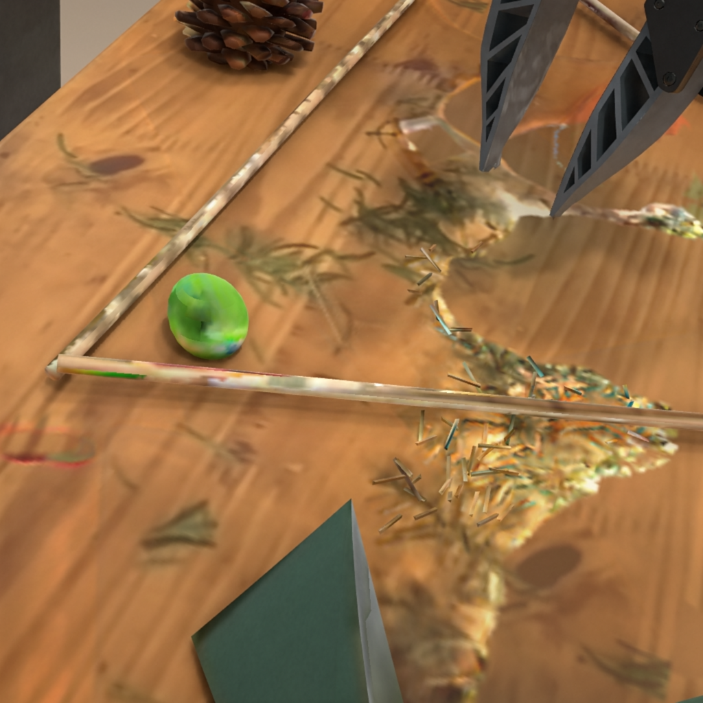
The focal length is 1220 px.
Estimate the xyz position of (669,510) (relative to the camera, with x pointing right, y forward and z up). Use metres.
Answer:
(0.098, 0.374, -0.049)

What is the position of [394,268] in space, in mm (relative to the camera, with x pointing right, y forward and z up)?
(16, 444, 30)

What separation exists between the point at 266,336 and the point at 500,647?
0.441ft

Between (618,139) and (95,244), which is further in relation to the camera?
(95,244)

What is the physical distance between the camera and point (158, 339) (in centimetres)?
39.7

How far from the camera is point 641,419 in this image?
38.6 cm

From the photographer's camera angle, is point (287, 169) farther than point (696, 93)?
Yes

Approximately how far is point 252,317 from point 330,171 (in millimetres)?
97

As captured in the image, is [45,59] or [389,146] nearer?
[389,146]

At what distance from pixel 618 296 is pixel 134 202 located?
0.183 m

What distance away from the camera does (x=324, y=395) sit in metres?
0.375

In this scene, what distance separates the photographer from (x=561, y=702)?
0.317m

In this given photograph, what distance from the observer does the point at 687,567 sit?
358 millimetres

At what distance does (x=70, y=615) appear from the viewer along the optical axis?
12.39 inches

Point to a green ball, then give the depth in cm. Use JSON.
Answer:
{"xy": [206, 301], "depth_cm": 38.0}

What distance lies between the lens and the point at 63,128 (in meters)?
0.480

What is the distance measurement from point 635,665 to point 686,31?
18.5 centimetres

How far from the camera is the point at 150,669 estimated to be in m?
0.307

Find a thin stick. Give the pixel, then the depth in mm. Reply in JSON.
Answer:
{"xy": [90, 334], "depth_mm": 382}
